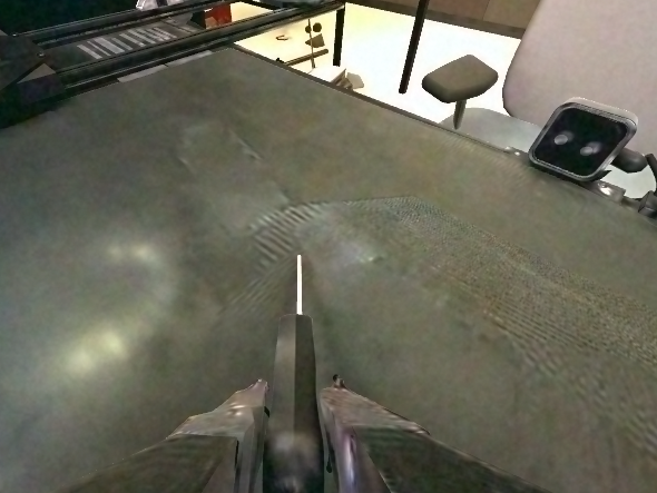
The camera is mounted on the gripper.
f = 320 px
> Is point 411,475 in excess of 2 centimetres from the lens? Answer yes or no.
yes
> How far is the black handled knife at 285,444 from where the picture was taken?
6.5 centimetres
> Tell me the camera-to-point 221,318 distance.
16.2 centimetres
